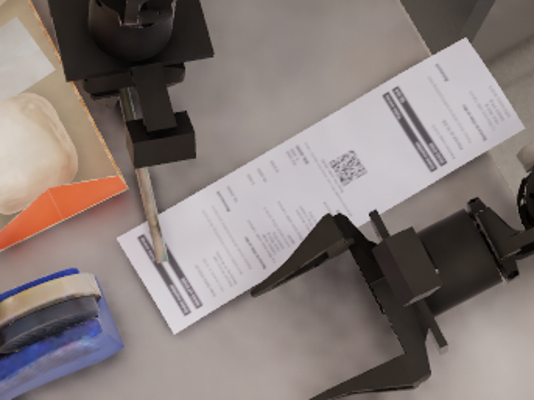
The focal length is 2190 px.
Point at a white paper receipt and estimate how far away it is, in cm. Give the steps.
Location: (274, 204)
Endpoints: (145, 286), (496, 81)
Apparent size = √((496 - 145)² + (286 - 81)²) = 406 px
True size ≈ 29.8 cm
Depth = focal length · true size / apparent size = 2190 · 29.8 / 406 = 160.7 cm
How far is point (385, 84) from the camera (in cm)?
159.3
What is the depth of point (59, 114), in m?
1.581
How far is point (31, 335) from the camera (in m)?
1.460
